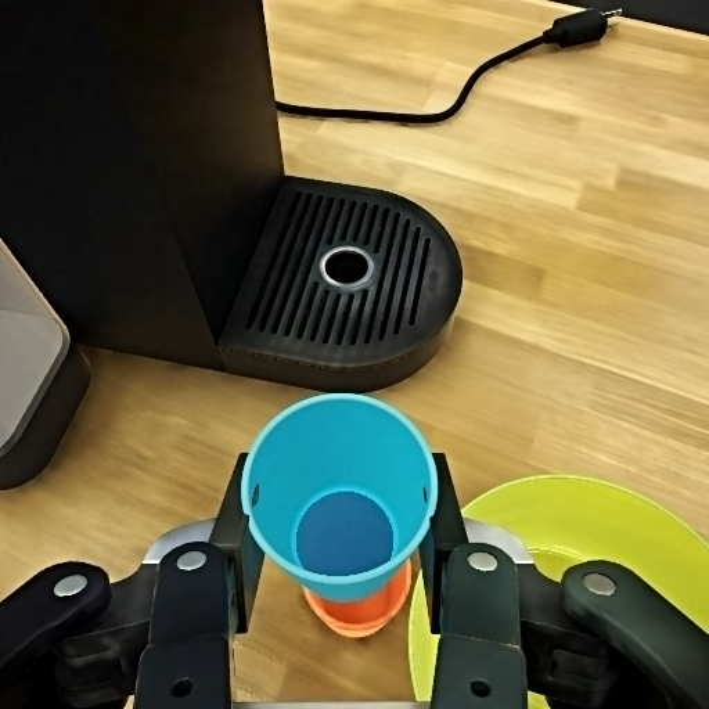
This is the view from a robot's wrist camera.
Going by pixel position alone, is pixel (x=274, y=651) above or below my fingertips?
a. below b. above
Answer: a
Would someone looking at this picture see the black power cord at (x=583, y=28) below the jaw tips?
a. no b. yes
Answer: a
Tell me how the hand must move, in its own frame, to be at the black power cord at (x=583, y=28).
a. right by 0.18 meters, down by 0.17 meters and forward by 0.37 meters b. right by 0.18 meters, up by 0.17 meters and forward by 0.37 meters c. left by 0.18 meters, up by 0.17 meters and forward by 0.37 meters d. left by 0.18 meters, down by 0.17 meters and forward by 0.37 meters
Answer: b
